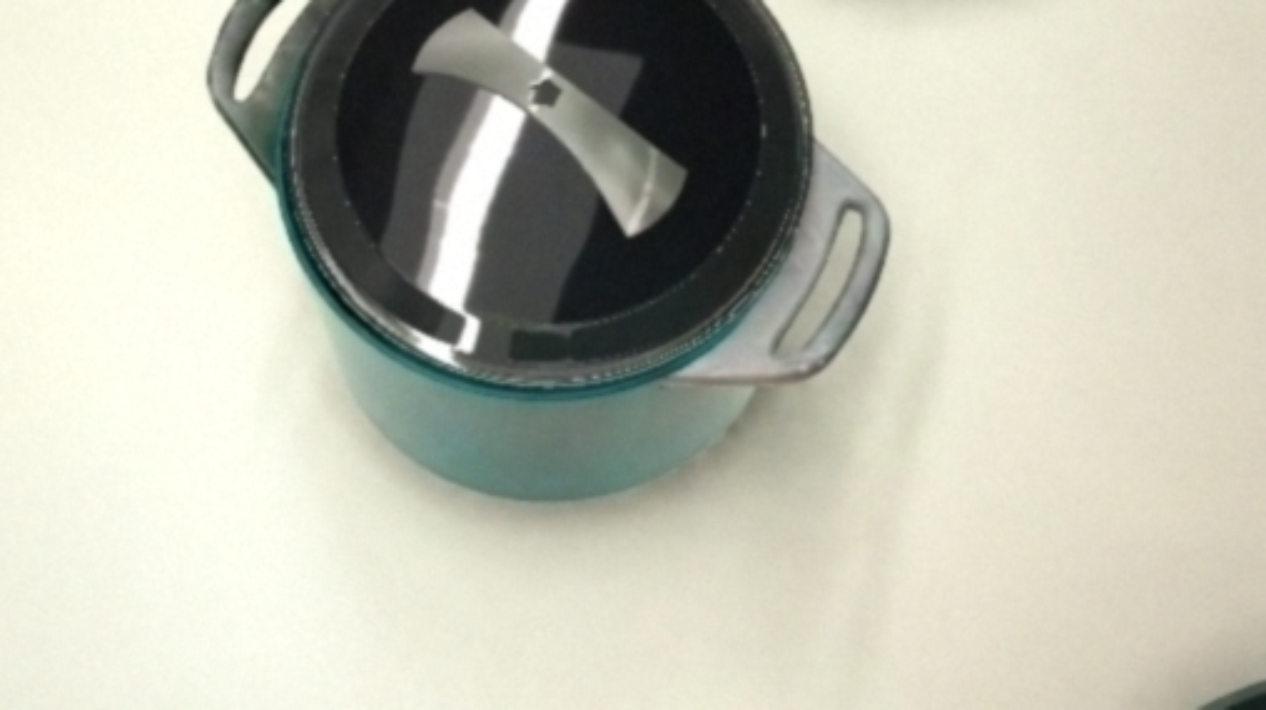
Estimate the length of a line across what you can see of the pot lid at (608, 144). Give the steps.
Actual size ~ 11.1 cm
Endpoints: (284, 144), (814, 144)
Apparent size = 814 - 284 = 530 px
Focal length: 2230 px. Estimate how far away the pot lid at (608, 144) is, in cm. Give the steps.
Depth = focal length * actual size / apparent size = 2230 * 11.1 / 530 = 46.7 cm
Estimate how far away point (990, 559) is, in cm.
51.1
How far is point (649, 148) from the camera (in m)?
0.455
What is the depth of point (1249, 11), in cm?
57.1
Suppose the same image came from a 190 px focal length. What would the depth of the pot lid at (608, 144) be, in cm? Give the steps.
Depth = focal length * actual size / apparent size = 190 * 11.1 / 530 = 4.0 cm
